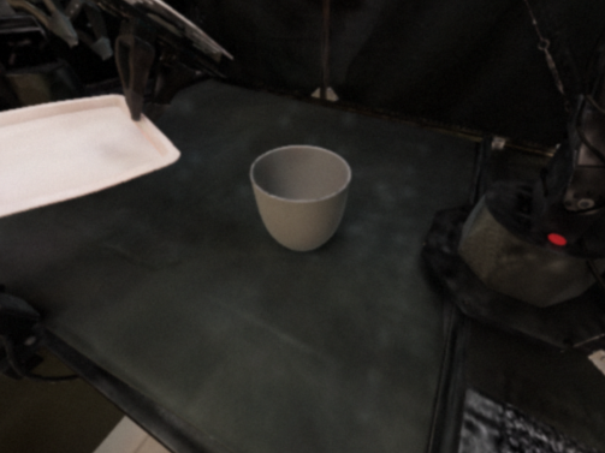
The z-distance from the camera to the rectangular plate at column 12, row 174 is 258 mm.
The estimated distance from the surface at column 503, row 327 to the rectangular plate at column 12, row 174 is 470 mm.
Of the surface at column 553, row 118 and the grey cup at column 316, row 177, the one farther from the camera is the surface at column 553, row 118.
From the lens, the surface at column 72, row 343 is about 308 mm away.
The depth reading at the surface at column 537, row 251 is 240 mm.
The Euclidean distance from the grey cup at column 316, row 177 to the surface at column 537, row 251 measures 274 mm.
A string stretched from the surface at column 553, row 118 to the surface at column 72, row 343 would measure 887 mm.
